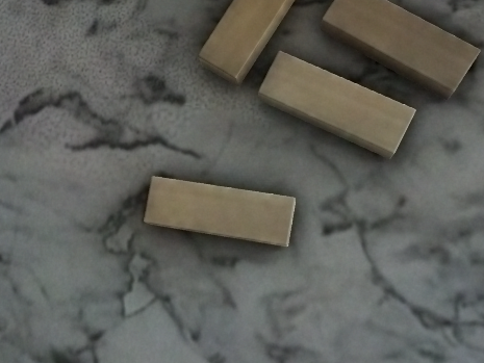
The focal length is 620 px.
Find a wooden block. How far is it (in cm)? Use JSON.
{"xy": [433, 54], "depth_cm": 30.7}
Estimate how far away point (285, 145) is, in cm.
33.1
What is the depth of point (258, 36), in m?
0.323
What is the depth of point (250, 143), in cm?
33.5
